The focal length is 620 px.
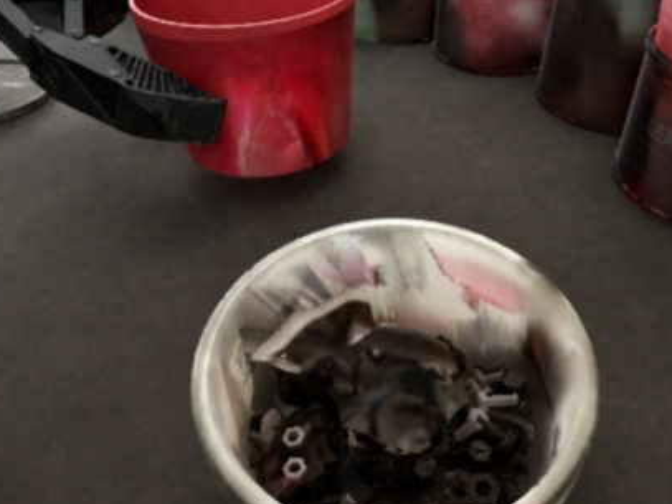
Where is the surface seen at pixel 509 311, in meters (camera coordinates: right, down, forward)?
(0.056, 0.019, 0.196)

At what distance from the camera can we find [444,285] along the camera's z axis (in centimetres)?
21.0

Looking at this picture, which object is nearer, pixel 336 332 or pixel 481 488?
pixel 481 488

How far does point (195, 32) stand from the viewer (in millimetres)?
271

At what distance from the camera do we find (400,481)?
185mm

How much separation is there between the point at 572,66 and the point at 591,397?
281 mm

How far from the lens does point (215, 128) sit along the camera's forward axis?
301mm

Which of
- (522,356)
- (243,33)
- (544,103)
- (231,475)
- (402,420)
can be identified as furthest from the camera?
(544,103)

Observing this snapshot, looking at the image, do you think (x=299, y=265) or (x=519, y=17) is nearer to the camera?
(x=299, y=265)

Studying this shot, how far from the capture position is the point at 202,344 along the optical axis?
6.69 inches

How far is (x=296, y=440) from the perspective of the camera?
7.31 inches

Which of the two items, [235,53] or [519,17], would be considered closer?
[235,53]

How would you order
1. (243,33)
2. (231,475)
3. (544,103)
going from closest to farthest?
(231,475) < (243,33) < (544,103)

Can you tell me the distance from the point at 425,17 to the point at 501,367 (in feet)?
1.232

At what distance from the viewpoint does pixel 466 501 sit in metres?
0.177

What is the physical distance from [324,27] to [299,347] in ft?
0.519

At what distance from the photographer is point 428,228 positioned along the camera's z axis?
7.80 inches

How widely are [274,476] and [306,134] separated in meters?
0.181

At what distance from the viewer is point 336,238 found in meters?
0.199

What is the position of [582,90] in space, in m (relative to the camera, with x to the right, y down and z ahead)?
(0.155, -0.102, 0.371)

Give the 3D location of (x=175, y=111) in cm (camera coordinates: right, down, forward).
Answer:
(-7.3, -6.5, 28.8)

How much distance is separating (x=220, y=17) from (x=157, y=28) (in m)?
0.094

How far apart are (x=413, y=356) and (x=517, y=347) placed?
0.134ft
